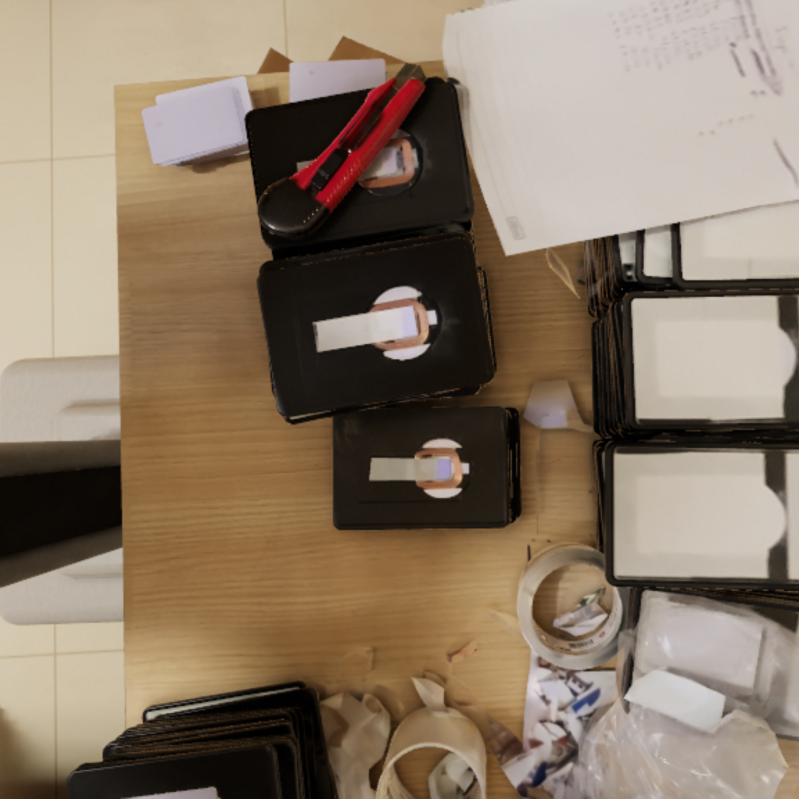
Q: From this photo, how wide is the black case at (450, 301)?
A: 0.102 meters
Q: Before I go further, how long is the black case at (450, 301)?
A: 0.151 meters
